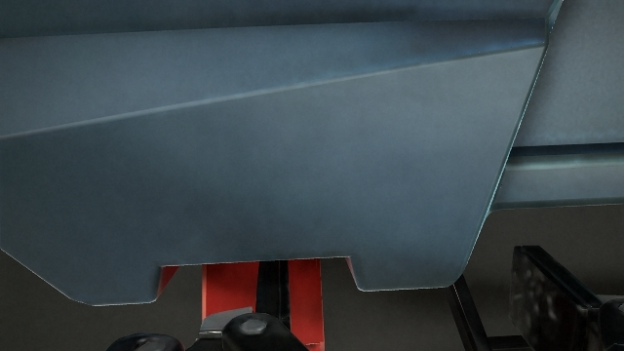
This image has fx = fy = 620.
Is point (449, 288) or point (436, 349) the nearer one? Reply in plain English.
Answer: Point (449, 288) is closer.
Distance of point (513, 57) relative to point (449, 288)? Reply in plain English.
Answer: The distance is about 9.0 cm.
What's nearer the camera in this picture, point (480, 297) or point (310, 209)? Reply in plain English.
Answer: Point (310, 209) is in front.
